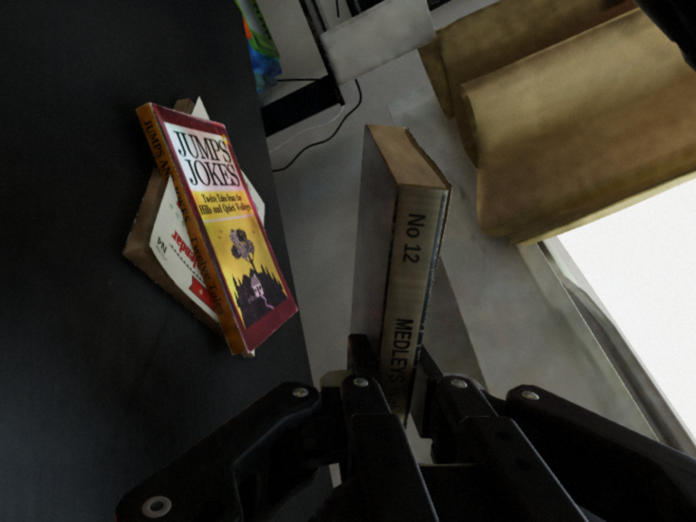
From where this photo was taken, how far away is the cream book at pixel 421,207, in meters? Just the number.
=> 0.113
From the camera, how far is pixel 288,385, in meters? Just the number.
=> 0.118
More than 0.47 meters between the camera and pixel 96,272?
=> No.
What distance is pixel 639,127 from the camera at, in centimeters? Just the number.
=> 58.7
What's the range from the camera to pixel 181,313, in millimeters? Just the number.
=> 267
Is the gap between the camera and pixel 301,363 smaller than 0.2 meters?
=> No.
